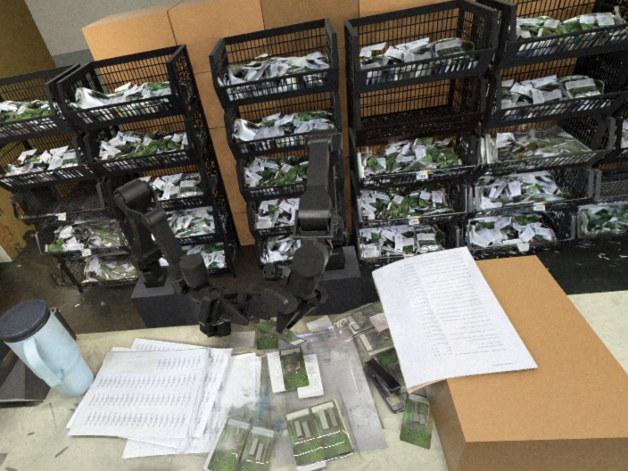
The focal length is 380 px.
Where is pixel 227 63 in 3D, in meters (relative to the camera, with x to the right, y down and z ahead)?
(-0.478, -0.917, 2.036)

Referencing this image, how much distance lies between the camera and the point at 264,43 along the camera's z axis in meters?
2.06

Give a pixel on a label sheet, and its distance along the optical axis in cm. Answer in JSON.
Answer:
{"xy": [198, 426], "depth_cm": 77.4}

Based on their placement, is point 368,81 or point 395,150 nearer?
point 368,81

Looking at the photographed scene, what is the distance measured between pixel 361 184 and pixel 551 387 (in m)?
1.53

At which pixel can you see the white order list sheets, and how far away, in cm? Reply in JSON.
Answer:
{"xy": [463, 332], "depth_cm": 74.0}

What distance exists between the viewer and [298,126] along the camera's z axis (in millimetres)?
2058

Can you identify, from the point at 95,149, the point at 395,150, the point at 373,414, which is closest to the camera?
the point at 373,414

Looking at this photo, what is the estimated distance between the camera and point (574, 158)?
2121 mm

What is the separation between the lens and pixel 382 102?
2.31m

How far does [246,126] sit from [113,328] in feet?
5.01

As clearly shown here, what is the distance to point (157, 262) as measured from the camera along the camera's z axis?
44.14 inches

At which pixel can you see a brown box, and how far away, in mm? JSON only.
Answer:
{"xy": [586, 392], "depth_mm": 648}

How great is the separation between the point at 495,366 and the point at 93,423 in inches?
32.42

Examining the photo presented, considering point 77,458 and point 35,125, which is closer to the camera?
point 77,458

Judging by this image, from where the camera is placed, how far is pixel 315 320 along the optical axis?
39.00 inches

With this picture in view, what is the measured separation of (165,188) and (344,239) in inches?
63.08

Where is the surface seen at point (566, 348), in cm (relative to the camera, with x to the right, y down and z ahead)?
(42.3, 19.4, 71.1)

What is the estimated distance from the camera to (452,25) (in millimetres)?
2092

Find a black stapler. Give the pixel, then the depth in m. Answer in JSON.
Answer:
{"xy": [392, 400], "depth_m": 0.806}

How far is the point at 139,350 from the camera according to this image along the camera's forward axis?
0.94 meters
